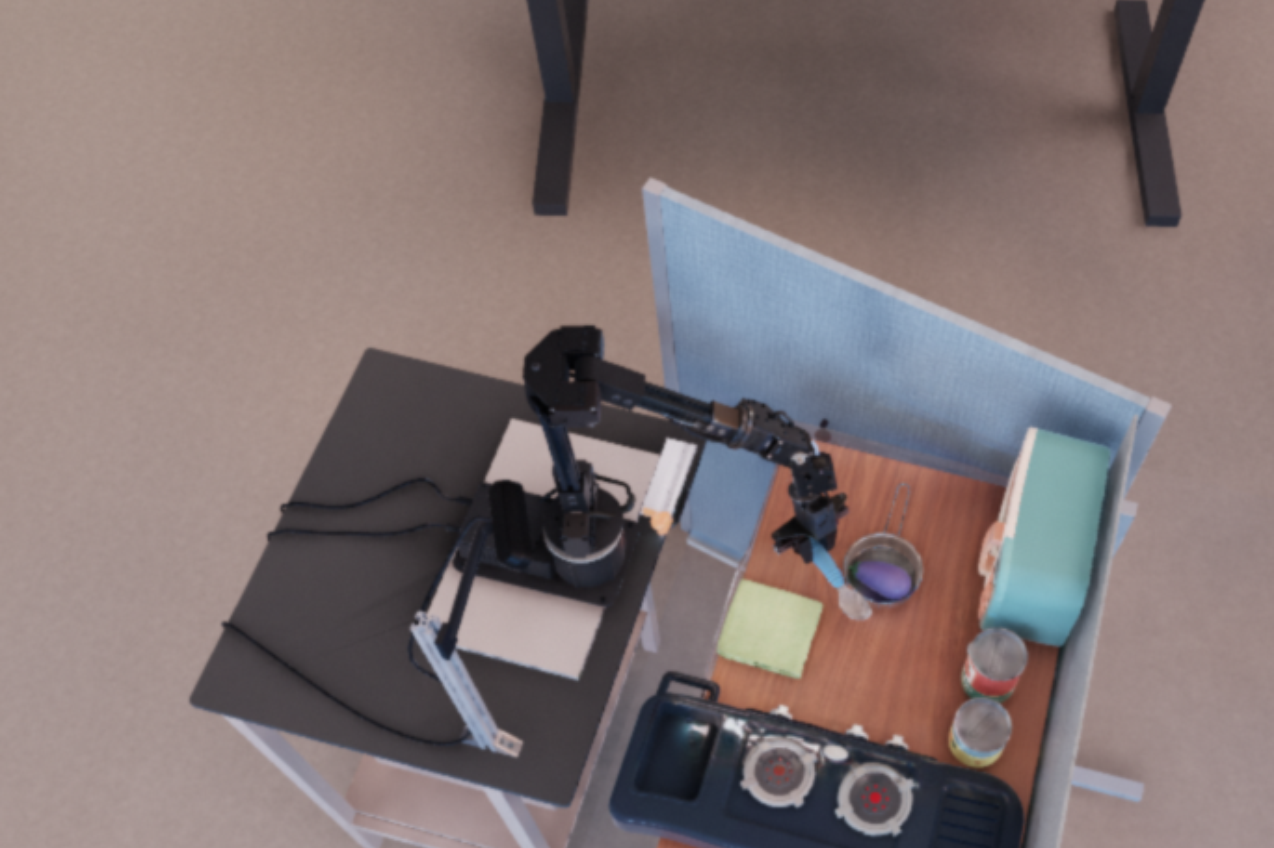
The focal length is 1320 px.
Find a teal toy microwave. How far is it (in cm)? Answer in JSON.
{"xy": [1053, 504], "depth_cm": 152.0}
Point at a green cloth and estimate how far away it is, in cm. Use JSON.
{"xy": [765, 614], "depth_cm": 160.7}
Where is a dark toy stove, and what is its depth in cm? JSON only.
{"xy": [711, 770], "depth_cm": 148.0}
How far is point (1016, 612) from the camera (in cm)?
152.0
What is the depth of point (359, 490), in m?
1.683
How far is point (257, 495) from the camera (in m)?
2.481
